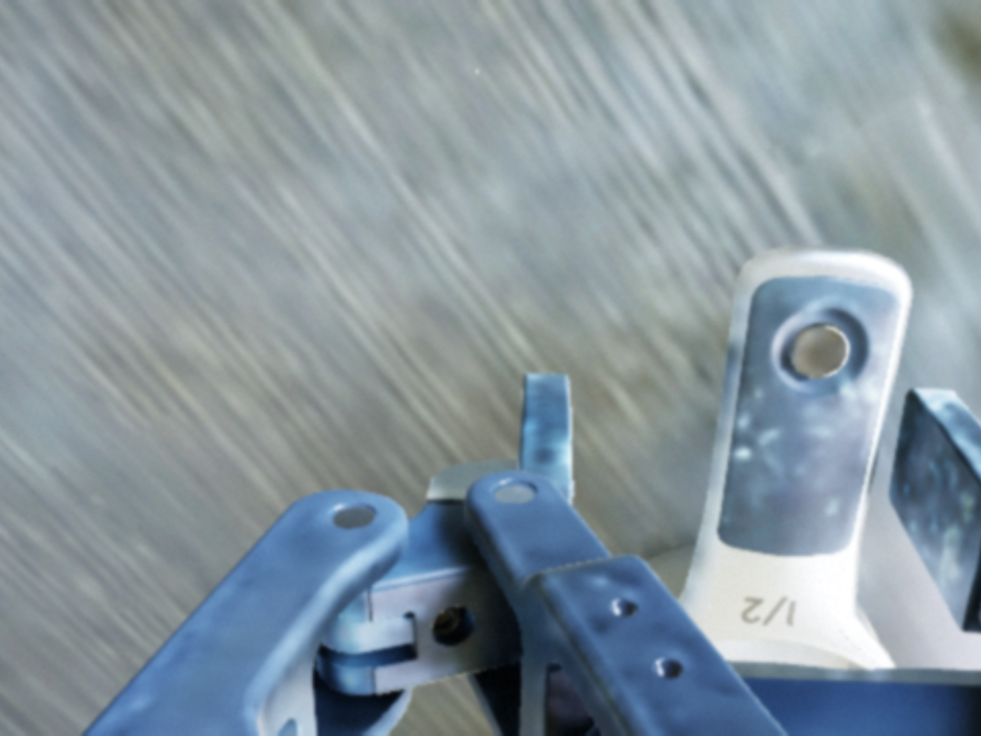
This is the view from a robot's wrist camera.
- Compared with the jaws, is point <526, 70> on the left or the right?
A) left B) right
- A) left
- am i left of point <70, 581>
A) Yes B) No
- B) No
- How far are the fingers' ends from point <254, 383>?
A) 9.1cm B) 15.1cm
- A) 9.1cm
- Is point <70, 581> still farther away than 5cm along the line the tool tip is pointing?
A) No B) Yes
- A) No
- Give the vertical distance between the gripper's pointing direction and point <70, 581> in the hand-mounted camera view.
A) up: 4.9cm B) down: 4.9cm
- B) down: 4.9cm
- What's the approach-axis offset to point <526, 70> from the fingertips?
A) 2.2cm B) 1.0cm
- A) 2.2cm
